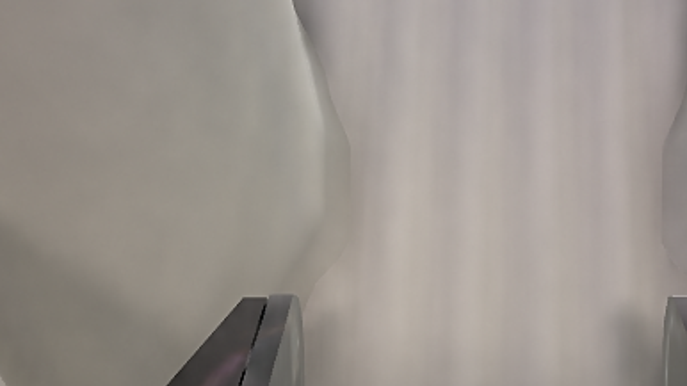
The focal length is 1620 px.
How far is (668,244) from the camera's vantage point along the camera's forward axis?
0.12 m

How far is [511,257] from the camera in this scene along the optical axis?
0.380ft

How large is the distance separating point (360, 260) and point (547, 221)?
1.4 cm

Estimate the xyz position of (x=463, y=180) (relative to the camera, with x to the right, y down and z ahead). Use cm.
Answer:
(0.9, -0.1, 11.9)

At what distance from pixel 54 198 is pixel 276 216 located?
0.89 inches

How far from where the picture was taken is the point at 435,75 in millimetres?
125

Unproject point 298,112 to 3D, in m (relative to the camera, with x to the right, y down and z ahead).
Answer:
(-0.003, -0.005, 0.106)

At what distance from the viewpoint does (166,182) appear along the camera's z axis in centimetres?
9.5

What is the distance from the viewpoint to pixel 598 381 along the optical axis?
11.0 centimetres

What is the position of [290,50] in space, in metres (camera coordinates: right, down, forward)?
(-0.003, -0.009, 0.105)

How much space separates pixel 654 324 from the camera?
0.368 ft

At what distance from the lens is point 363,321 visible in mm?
114

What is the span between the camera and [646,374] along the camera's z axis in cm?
11.0

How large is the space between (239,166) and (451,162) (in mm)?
25

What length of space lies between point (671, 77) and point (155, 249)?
4.6 cm

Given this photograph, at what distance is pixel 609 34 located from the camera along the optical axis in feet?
0.41

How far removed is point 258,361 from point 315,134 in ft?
0.15
